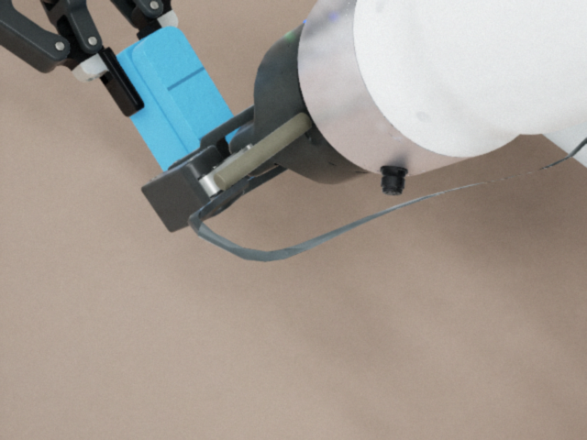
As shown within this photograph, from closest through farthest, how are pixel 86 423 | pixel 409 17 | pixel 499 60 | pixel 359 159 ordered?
pixel 499 60 → pixel 409 17 → pixel 359 159 → pixel 86 423

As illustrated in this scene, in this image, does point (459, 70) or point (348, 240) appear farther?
point (348, 240)

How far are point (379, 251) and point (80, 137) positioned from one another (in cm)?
23.1

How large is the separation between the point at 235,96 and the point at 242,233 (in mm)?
129

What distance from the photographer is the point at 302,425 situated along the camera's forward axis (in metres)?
0.711

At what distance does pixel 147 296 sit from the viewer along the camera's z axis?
2.518 ft

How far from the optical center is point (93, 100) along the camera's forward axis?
877 mm

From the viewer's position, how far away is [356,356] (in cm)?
74.4

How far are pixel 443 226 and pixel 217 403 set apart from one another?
20.4 cm

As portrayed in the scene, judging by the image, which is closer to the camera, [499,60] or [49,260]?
[499,60]

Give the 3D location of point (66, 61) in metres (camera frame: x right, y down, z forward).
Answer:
(-0.123, -0.086, 0.648)

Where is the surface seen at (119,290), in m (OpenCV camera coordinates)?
(-0.112, 0.045, 0.770)

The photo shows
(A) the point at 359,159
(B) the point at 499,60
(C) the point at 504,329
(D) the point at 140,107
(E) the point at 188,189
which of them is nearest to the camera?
(B) the point at 499,60

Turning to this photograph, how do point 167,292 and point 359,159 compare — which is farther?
point 167,292

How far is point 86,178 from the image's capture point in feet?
2.720

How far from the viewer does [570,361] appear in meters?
0.746

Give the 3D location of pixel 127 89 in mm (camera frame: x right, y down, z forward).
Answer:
(-91, -71, 651)

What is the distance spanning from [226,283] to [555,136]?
0.899ft

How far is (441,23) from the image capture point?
39.7cm

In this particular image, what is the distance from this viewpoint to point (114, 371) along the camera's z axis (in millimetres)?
731

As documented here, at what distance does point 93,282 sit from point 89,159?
108mm

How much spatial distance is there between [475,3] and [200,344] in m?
0.410

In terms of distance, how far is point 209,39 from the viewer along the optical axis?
92.2 cm
